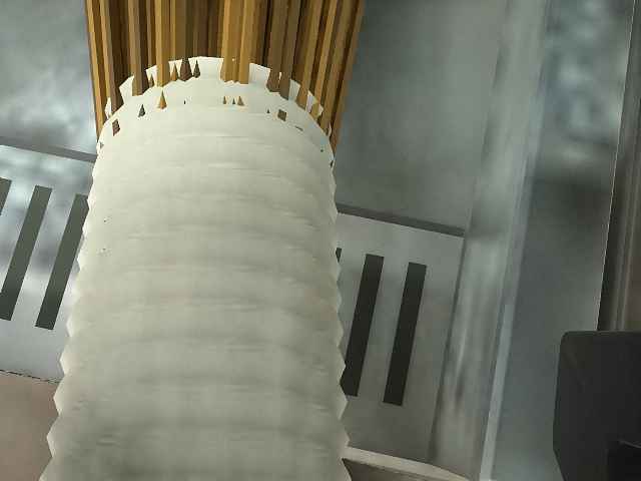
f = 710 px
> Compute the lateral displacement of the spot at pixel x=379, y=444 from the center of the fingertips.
Something like 2.8 centimetres to the right.
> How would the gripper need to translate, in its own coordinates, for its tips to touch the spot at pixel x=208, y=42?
The spot at pixel x=208, y=42 is 0.7 centimetres to the left, 3.9 centimetres up and 5.5 centimetres forward.
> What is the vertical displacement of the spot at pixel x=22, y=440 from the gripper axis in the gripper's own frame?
Estimate: 3.3 centimetres down.
